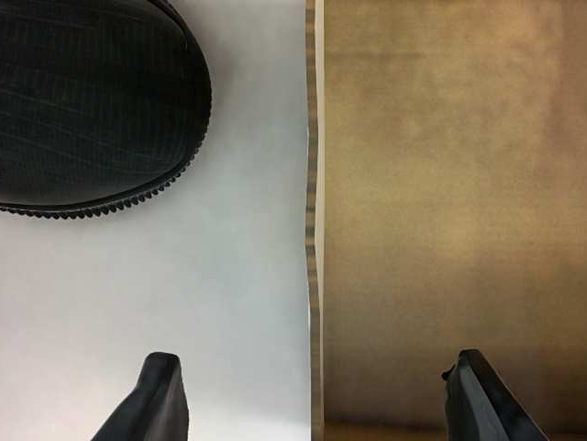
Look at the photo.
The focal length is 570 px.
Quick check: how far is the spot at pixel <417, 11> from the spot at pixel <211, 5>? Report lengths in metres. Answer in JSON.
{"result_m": 0.080}
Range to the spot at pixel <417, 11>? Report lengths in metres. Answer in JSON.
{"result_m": 0.220}
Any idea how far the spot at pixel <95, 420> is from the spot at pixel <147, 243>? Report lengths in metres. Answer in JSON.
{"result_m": 0.074}
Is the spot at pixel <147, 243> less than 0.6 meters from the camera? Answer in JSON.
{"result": true}
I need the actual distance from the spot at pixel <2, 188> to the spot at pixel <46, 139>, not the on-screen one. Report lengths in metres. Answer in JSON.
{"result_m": 0.032}
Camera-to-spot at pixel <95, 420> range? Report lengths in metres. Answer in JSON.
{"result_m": 0.230}
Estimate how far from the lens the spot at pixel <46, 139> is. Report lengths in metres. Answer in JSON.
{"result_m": 0.179}
